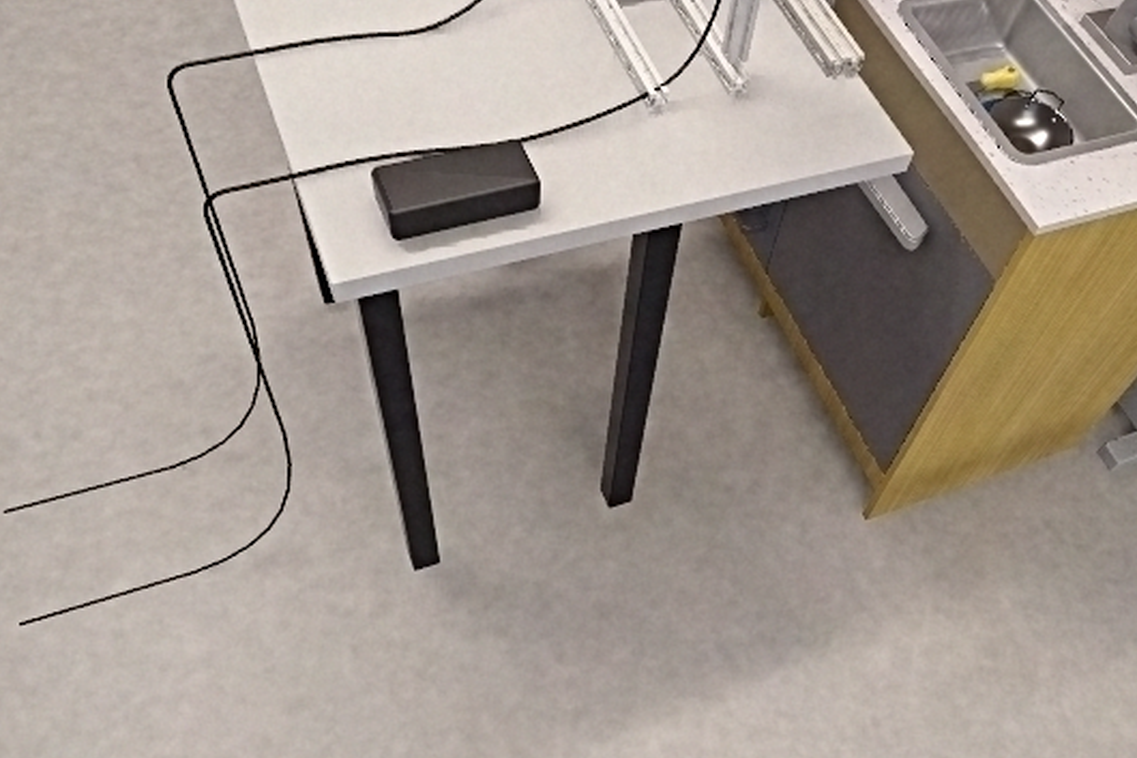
**Question:** Tell me if the power supply would slide into a 100 mm opening without touching the sides. Answer in JSON.
**Answer:** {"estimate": true}

**Question:** Looking at this photo, what's the depth of the cabinet door at (884, 273) in millimeters? Answer in JSON.
**Answer:** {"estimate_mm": 1270}

**Question:** Distance between the cabinet door at (884, 273) and the power supply at (477, 194) please
Report lengths in millimeters. Answer in JSON.
**Answer:** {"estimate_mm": 571}

**Question:** I'd like the real length of the power supply, please. Report lengths in millimeters. Answer in JSON.
**Answer:** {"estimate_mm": 133}

**Question:** How far is the power supply from where the picture was taken in millimeters? Answer in JSON.
**Answer:** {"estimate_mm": 867}

